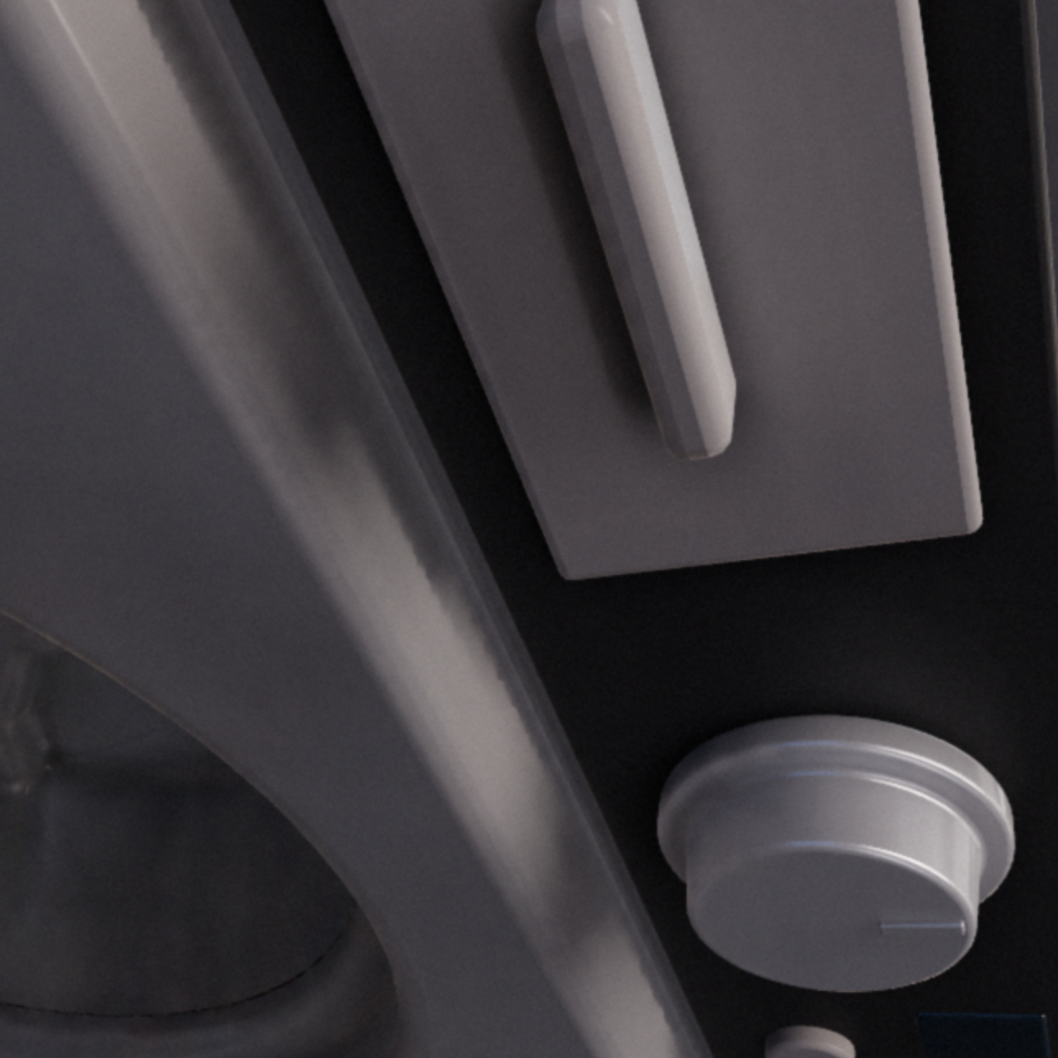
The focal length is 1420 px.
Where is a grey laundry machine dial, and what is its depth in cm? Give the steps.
Position in the image: (887, 891)
Endpoints: (659, 837), (1009, 869)
Apparent size = √((1009 − 659)² + (869 − 837)²) = 351 px
True size ≈ 4.9 cm
Depth = focal length × true size ÷ apparent size = 1420 × 4.9 ÷ 351 = 19.8 cm
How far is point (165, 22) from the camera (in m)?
0.14
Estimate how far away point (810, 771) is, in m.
0.20
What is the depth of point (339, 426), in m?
0.17
